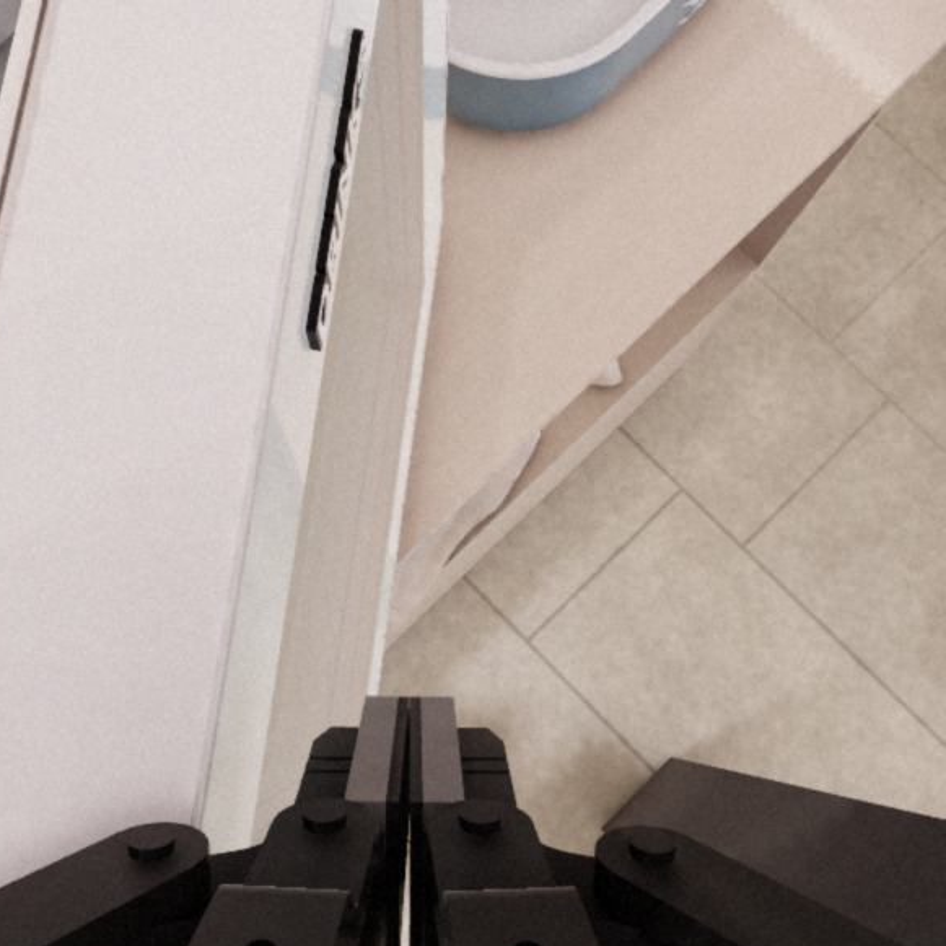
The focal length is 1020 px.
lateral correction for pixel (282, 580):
Left
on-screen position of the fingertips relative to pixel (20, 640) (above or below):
Below
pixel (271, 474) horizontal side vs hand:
Left
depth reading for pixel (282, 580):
183 millimetres
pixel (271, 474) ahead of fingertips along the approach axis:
8 millimetres
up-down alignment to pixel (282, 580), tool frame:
21 millimetres up
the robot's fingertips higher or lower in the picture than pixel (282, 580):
Lower
